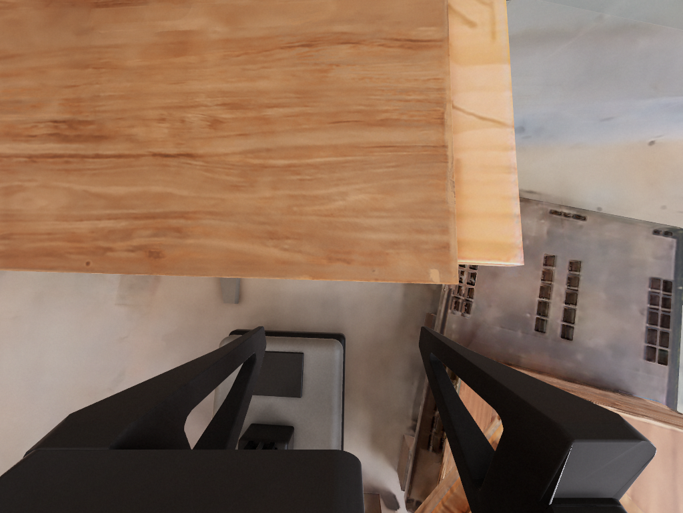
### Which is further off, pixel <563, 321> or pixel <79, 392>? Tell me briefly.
Of pixel <563, 321> and pixel <79, 392>, the one sitting further away is pixel <79, 392>.

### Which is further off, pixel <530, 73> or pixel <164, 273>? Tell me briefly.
Of pixel <530, 73> and pixel <164, 273>, the one sitting further away is pixel <530, 73>.

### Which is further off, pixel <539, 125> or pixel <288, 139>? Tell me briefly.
Of pixel <539, 125> and pixel <288, 139>, the one sitting further away is pixel <539, 125>.

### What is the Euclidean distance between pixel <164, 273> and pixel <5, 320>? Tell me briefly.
As the crow flies, pixel <164, 273> to pixel <5, 320> is 177.2cm.

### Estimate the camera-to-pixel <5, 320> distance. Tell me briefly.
The distance between the lens and pixel <5, 320> is 107.0cm.

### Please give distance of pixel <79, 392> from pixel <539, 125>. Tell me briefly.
The distance from pixel <79, 392> to pixel <539, 125> is 248.6cm.

